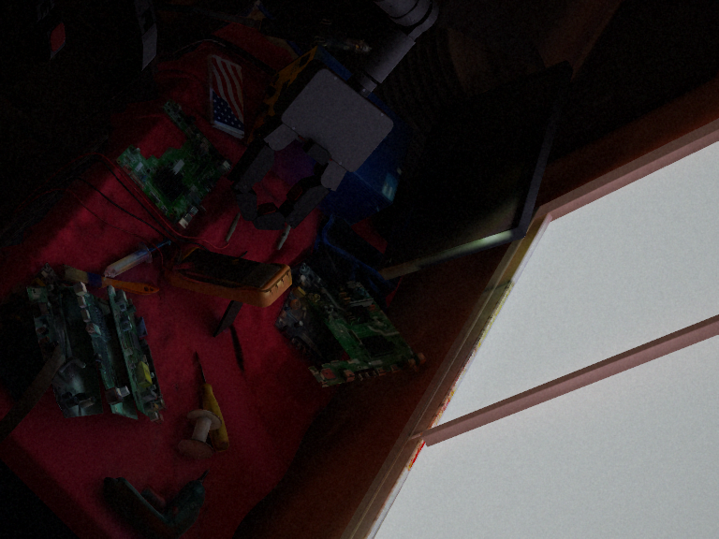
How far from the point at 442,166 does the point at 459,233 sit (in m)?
0.245

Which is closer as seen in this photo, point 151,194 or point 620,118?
point 151,194

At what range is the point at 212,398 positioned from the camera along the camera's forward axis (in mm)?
2386

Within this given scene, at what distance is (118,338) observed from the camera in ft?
7.326

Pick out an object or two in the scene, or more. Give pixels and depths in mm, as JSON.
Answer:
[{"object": "green circuit board", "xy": [361, 327], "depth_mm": 2610}, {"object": "black monitor", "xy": [463, 164], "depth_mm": 2783}, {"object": "yellow multimeter", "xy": [250, 283], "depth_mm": 2357}, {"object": "teal cordless screwdriver", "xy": [127, 498], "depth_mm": 2179}]

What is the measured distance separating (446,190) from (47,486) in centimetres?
95.1

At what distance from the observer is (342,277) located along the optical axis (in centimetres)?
271.7

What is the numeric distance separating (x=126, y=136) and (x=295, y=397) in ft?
1.694

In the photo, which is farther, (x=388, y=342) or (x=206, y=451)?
(x=388, y=342)

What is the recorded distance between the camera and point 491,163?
8.949 feet

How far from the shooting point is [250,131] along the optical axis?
2.688m

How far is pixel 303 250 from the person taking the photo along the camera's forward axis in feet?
8.806

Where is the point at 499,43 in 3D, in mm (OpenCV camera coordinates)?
(292, -472, 3175)

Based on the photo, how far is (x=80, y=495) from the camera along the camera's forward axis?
2173 millimetres

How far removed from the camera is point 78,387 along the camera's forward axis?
2.147m

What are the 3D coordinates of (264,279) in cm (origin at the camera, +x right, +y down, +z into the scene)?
(-14.8, 1.5, 236.4)

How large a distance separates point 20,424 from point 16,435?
1.7 cm

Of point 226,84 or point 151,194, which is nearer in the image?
point 151,194
